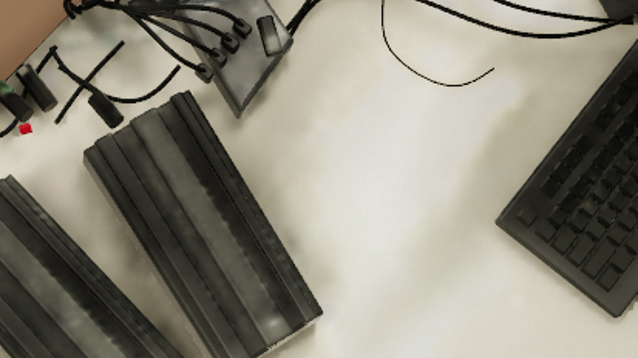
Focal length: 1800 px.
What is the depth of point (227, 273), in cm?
166.6
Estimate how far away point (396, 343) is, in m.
1.718
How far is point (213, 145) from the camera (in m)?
1.692
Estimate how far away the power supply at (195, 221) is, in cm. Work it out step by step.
Physical size ≈ 25.4 cm
Endpoints: (131, 119), (275, 348)
Apparent size = √((275 - 131)² + (348 - 119)²) = 271 px
Distance = focal length · physical size / apparent size = 1800 · 25.4 / 271 = 168.7 cm
